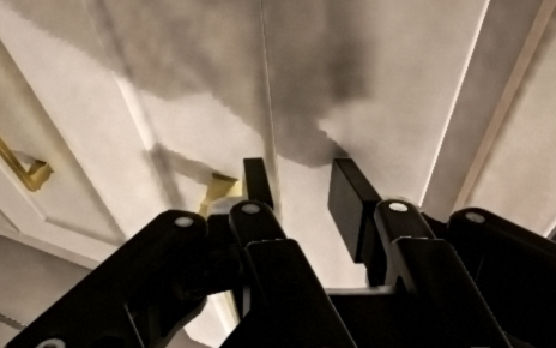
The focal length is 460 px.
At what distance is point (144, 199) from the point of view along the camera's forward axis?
0.865 ft

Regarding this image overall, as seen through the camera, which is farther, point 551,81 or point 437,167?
point 437,167

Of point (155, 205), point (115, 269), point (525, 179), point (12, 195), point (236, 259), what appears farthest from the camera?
point (12, 195)

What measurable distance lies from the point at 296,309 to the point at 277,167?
4.41 inches

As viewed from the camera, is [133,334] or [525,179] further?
[525,179]

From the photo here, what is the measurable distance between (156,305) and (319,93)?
0.084 meters

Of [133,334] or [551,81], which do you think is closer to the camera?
[133,334]

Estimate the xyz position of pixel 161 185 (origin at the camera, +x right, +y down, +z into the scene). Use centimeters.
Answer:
(-6.3, 0.6, 24.2)

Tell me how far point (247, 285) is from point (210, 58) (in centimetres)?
8.9

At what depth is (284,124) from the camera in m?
0.169

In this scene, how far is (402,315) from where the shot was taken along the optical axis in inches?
3.79

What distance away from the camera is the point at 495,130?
204mm

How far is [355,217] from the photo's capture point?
0.477ft

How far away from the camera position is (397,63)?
13.2cm

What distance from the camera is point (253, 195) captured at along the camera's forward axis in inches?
5.48

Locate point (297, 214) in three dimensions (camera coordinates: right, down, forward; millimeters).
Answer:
(8, 18, 216)

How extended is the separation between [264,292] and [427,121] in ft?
0.274

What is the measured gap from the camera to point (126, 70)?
0.181 metres

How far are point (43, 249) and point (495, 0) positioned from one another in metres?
0.675

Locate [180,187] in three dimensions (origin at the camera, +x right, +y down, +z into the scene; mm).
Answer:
(-53, 7, 246)

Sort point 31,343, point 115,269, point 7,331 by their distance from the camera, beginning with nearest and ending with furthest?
1. point 31,343
2. point 115,269
3. point 7,331

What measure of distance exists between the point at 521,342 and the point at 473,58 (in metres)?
0.155

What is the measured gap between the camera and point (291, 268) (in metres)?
0.094
